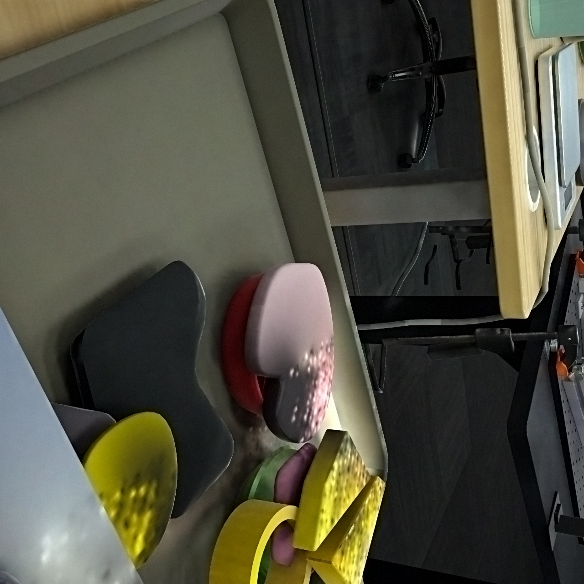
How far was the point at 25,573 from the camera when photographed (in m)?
0.23

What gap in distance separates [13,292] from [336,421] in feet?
1.01

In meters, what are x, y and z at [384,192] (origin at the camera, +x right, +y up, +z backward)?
(0.127, 0.137, -0.973)

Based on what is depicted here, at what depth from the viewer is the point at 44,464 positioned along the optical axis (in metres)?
0.24

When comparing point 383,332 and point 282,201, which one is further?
point 383,332

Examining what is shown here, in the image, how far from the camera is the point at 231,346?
0.39 metres

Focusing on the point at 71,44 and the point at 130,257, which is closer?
the point at 71,44

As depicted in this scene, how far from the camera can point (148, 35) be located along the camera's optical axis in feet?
1.08

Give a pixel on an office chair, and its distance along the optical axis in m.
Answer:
(377, 81), 2.389 m

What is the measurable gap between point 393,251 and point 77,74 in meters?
2.38

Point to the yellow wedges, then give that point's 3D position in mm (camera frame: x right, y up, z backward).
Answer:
(339, 469), at (27, -100, -401)

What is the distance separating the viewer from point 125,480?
27.3cm

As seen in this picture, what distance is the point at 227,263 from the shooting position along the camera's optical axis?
0.40 meters

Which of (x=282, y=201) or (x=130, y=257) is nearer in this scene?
(x=130, y=257)

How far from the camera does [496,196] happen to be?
2.269ft

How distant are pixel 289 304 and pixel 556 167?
1.725 ft

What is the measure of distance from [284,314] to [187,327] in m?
0.07

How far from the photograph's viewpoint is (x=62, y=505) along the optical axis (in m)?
0.24

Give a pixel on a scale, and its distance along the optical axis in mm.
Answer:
(551,115), 780 mm

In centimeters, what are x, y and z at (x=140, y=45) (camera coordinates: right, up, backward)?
(-7.2, 11.7, -33.5)
